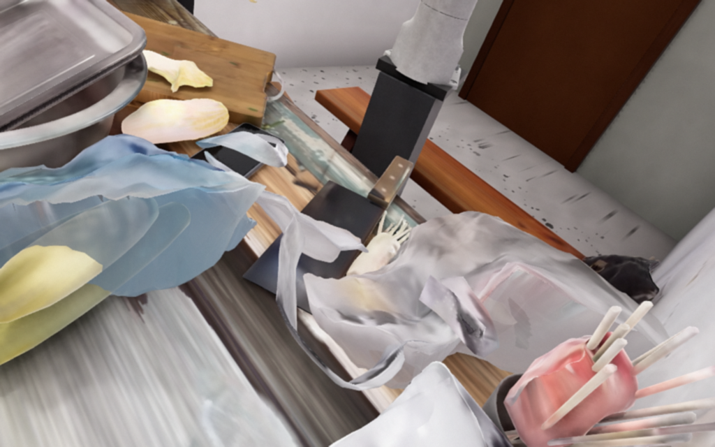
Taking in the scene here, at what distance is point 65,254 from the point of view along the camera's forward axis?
0.294 m

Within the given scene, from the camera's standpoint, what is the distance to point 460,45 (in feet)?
3.094

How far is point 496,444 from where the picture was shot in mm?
280

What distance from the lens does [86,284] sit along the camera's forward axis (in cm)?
33.4

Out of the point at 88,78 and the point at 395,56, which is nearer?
the point at 88,78

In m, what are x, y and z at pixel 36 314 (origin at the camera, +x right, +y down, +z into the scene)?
(-0.222, 0.063, 0.306)

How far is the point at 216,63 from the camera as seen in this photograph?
72.2 centimetres

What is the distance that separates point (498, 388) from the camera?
1.047 feet

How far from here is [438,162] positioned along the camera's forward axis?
51.94 inches

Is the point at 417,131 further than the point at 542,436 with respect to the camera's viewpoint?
Yes

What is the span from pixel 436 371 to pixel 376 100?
81.0cm

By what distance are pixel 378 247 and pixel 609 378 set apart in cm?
27.6

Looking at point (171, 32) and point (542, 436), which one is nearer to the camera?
point (542, 436)

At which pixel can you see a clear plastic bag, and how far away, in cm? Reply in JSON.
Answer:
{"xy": [410, 327], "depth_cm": 33.5}

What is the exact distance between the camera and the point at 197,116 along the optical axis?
550mm

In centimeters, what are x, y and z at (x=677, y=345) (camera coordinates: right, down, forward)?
(18.5, 7.0, 25.5)

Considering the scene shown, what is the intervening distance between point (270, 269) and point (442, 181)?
870mm

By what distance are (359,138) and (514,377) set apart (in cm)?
82.7
